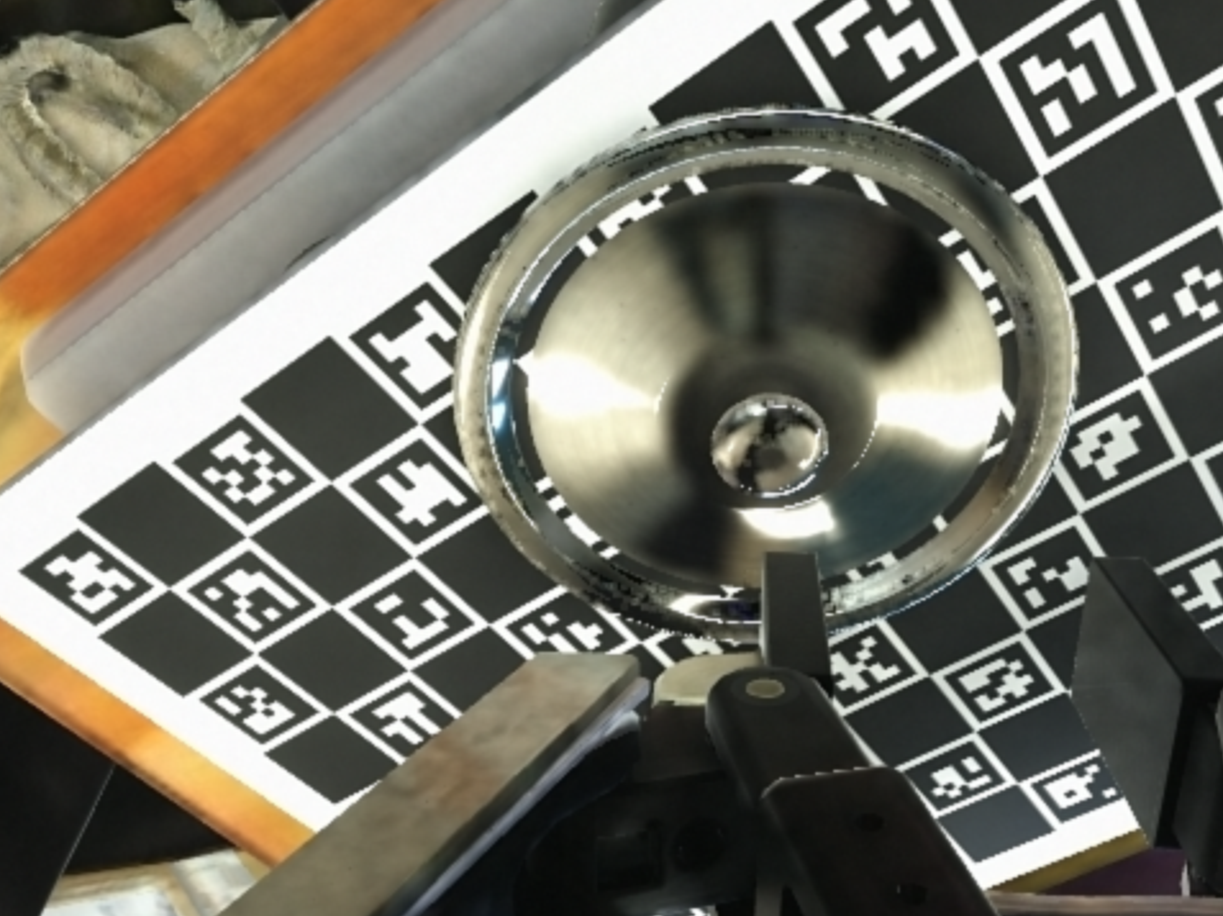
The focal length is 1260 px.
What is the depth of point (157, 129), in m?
0.71
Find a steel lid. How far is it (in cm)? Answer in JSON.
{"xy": [862, 342], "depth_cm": 19.2}
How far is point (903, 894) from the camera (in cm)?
8.9
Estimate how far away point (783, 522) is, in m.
0.21
